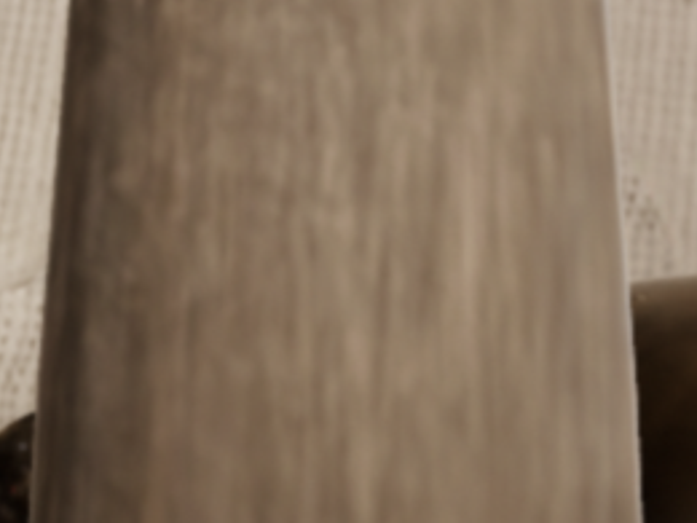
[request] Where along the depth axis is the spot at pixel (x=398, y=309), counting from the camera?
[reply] 3.6 inches or so.
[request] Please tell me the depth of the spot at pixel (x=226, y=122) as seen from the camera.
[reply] I'd estimate 3.7 inches.
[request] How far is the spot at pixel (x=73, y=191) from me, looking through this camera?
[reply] Approximately 3.7 inches.
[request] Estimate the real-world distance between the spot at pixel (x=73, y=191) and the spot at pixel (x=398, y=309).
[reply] My estimate is 0.7 inches.
